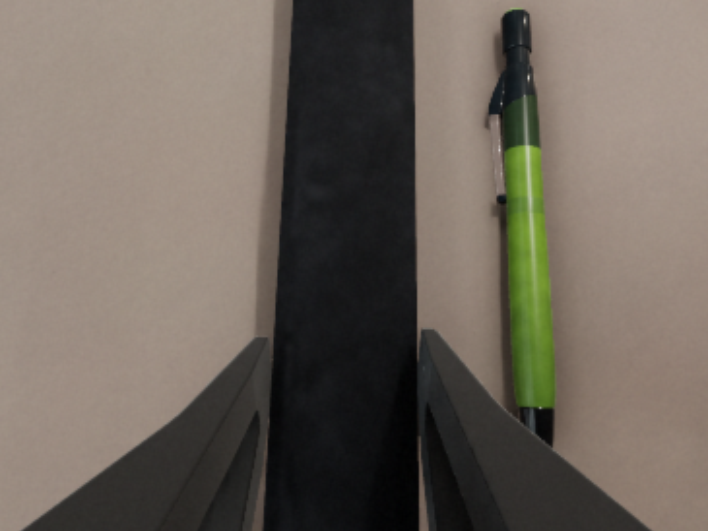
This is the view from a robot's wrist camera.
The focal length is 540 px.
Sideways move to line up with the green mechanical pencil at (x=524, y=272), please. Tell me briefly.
Should be 5.1 cm right.

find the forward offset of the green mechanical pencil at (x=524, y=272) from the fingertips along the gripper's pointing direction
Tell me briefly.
Something like 4.1 cm.

